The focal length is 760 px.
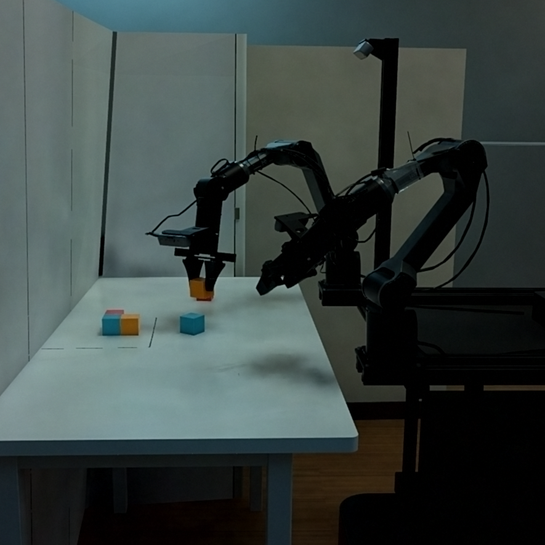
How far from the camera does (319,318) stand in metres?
3.082

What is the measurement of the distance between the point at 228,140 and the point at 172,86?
22.3 cm

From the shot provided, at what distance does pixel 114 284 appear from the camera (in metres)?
2.216

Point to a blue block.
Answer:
[191,326]

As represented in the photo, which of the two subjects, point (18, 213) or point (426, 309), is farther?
point (426, 309)

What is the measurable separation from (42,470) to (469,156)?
1.110m

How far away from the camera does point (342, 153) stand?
2.956 metres

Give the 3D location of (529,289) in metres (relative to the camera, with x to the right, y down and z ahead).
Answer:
(0.712, 0.046, 2.103)

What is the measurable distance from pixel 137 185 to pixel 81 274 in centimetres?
38.1

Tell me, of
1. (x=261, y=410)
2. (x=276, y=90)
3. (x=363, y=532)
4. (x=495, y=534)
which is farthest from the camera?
(x=276, y=90)

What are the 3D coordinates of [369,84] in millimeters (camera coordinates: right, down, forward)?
(373, -721, 2912)

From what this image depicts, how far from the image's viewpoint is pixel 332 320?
3.088m

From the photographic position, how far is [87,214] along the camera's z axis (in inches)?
79.56

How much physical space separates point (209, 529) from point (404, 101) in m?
1.723

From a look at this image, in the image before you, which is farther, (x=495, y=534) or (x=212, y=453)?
(x=495, y=534)

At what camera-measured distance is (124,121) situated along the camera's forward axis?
2.224 metres

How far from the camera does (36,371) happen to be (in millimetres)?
1449

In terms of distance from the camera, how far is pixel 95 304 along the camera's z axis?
197.3 cm
